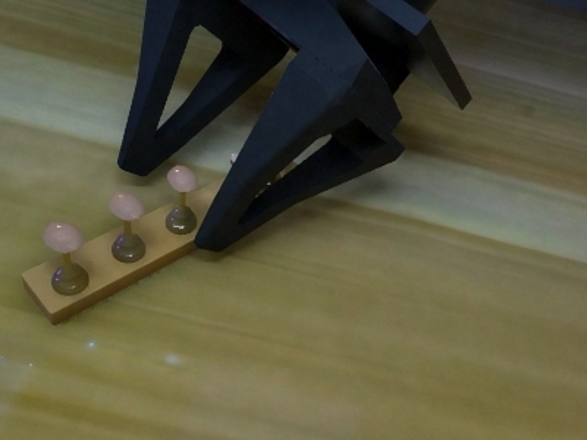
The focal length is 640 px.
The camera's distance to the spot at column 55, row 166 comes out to 25.9 cm.
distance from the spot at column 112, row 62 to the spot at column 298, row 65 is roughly 15.3 cm
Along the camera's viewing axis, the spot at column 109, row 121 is 28.1 cm out.
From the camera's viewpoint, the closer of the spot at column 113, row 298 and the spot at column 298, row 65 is the spot at column 298, row 65.
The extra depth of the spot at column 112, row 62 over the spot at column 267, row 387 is 10.0 cm.
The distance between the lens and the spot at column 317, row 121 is 18.6 cm.
